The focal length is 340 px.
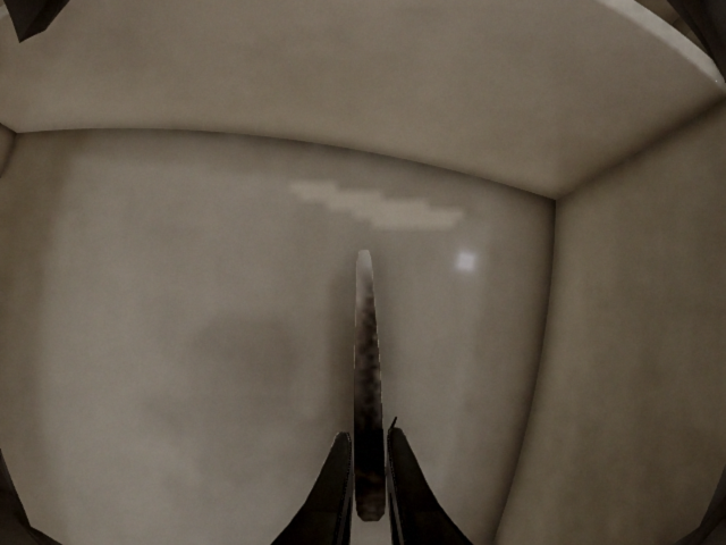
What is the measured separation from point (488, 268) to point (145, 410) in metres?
0.16

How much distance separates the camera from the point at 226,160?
0.440 feet

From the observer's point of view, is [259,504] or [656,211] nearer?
[656,211]

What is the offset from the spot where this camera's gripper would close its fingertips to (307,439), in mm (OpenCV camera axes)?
(-24, 15, 28)

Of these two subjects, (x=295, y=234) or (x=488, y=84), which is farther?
(x=295, y=234)

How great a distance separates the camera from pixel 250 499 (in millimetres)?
119

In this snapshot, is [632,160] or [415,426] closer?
[632,160]

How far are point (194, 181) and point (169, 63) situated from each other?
0.06 meters

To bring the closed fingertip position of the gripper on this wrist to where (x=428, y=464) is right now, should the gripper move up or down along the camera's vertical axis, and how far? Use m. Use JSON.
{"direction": "down", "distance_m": 0.028}

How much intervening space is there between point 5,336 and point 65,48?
179 millimetres

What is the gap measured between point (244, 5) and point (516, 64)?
68 mm

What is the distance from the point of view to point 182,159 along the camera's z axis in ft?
0.44

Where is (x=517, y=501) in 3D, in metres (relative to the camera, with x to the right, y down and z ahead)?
(0.067, 0.099, 0.111)

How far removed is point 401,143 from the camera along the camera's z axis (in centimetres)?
12.2

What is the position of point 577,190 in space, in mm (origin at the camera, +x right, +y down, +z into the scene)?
(89, -34, 116)

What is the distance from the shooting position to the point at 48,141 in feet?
0.45

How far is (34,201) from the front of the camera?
0.432 feet

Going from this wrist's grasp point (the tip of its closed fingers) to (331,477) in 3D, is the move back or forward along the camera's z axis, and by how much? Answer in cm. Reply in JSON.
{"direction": "back", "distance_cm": 2.5}

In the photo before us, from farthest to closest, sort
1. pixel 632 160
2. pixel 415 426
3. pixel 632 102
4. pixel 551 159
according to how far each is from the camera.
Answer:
pixel 415 426 → pixel 551 159 → pixel 632 160 → pixel 632 102

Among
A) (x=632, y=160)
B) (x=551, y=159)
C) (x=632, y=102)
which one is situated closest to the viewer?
(x=632, y=102)

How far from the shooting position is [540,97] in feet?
0.24

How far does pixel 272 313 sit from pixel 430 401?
71 mm

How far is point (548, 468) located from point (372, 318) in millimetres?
91

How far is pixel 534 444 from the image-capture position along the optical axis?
0.11m

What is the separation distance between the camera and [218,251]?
0.13m

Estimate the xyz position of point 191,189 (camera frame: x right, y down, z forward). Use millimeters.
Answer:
(-76, -37, 133)

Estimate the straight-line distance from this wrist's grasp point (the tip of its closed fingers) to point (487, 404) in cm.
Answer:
5.8
